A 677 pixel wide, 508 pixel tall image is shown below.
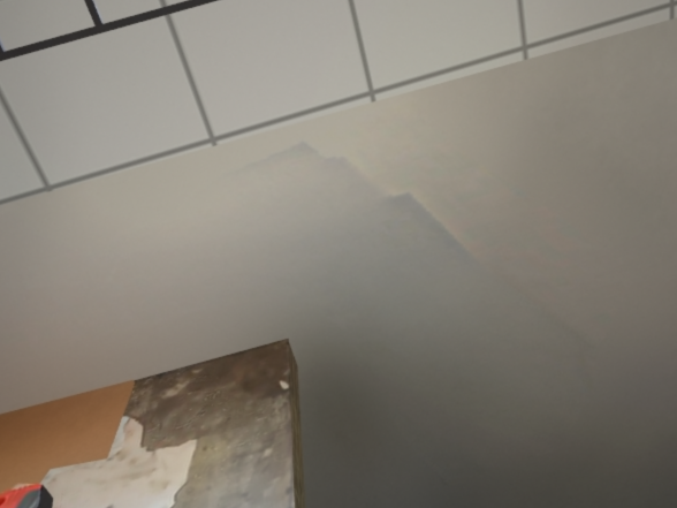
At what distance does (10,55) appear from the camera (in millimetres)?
464

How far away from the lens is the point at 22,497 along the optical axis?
37.4 centimetres

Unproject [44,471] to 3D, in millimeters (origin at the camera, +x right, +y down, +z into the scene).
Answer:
(-212, 157, 417)

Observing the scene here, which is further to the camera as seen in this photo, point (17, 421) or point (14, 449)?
point (17, 421)

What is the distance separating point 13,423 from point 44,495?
0.134 meters

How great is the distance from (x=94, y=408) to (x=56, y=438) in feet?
0.113

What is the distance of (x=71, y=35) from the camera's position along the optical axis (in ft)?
1.527

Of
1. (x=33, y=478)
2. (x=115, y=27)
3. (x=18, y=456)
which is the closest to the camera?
(x=33, y=478)

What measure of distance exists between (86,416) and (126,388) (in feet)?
0.118

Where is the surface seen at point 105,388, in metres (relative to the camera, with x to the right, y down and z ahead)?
(-0.199, 0.115, 0.492)

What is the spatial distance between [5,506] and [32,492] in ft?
0.057

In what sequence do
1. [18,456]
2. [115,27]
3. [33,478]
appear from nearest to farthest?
[33,478] < [18,456] < [115,27]

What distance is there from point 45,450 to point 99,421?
42mm

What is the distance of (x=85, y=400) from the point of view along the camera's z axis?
1.588 ft

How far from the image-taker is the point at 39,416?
1.576 ft

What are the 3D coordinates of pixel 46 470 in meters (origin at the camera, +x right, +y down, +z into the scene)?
(-0.211, 0.157, 0.419)

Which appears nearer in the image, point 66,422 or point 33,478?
point 33,478

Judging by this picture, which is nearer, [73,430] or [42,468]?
[42,468]

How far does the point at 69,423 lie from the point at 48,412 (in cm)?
3.4

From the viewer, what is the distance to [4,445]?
18.00 inches

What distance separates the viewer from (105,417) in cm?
45.5

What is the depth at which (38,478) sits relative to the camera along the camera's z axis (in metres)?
0.411

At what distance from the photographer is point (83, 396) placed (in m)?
0.490
